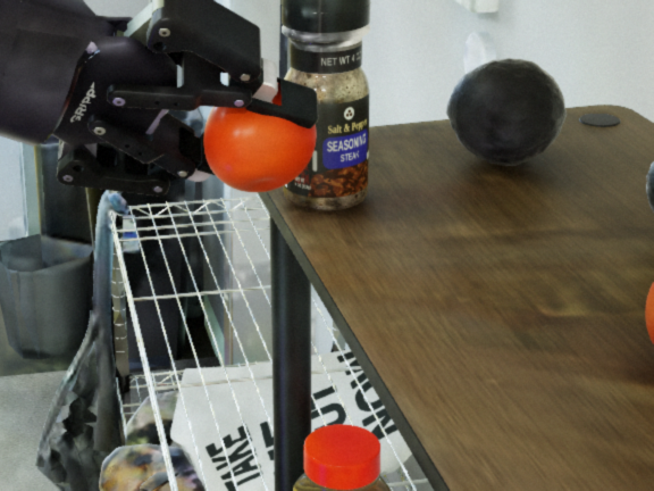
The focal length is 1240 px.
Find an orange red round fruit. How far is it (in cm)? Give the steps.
Position in the image: (242, 150)
Edge pixels: (203, 139), (307, 164)
Apparent span = √((307 − 203)² + (164 − 139)²) = 107 px
Actual span ≈ 5.5 cm
Distance from the camera = focal length × actual span ÷ apparent span = 1240 × 5.5 ÷ 107 = 63.7 cm
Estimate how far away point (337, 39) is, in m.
0.710
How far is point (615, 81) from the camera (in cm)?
116.8
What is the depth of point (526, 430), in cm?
53.2
